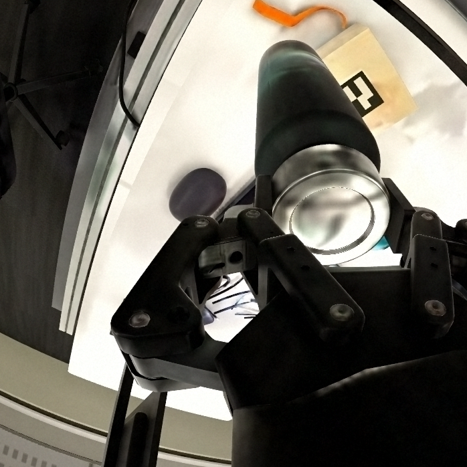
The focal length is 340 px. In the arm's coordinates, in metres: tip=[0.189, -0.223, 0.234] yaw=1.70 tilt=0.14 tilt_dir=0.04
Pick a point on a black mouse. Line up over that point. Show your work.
Black mouse: at (191, 193)
Going straight down, the gripper lands at: (293, 73)
Offset right in the image ≈ -0.146 m
Offset up in the image ≈ -0.208 m
Image right, in the arm's axes = (cos(yaw), sin(yaw)) = (cos(1.70), sin(1.70)) = (-0.129, 0.992)
Image up, in the arm's axes = (-sin(yaw), cos(yaw)) = (-0.992, -0.129)
Move = offset right × image right + offset up × image up = -0.146 × (-0.129, 0.992) + (-0.208) × (-0.992, -0.129) = (0.225, -0.118) m
Goal = tip + move = (0.189, -0.223) + (0.225, -0.118) = (0.414, -0.341) m
Distance to move = √(0.225² + (-0.118)²) = 0.254 m
Already lined up (within 0.02 m)? 0.254 ≥ 0.02, so no
